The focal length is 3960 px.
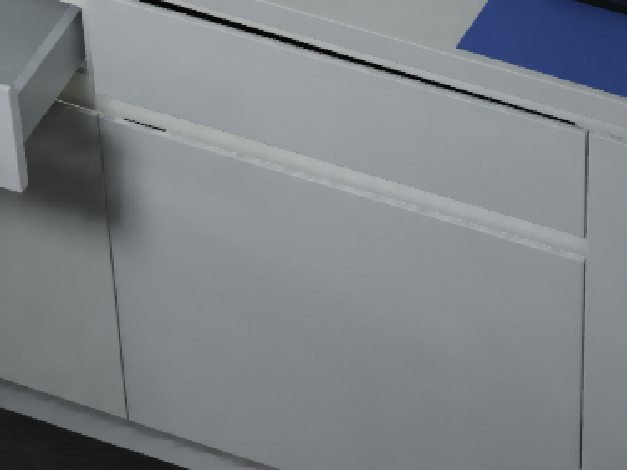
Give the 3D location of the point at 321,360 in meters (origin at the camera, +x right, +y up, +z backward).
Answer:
(0.010, -0.147, -4.650)

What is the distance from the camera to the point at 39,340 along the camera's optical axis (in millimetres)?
4857

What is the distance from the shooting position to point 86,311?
15.677ft

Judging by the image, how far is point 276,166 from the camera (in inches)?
175.50

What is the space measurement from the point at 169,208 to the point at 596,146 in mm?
605

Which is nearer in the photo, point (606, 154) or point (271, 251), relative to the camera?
point (606, 154)

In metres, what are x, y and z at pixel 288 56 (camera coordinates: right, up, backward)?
(-0.027, 0.195, -4.313)

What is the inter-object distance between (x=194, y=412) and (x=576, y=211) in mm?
730

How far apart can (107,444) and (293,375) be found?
42.4 cm

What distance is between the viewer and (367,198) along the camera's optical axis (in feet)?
14.503

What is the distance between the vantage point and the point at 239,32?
4327 mm

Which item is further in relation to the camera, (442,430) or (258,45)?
(442,430)

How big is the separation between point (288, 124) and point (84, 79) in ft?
0.890

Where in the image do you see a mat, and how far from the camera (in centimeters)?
[537,24], 422.5 centimeters

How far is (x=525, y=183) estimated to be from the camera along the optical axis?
4288 millimetres

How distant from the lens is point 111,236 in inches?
183.58

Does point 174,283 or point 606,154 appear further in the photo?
point 174,283

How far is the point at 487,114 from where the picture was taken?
4.240m

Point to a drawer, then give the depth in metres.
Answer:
(447, 126), 4.280 metres

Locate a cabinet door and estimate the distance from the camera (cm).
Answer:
(470, 420), 460.7 cm
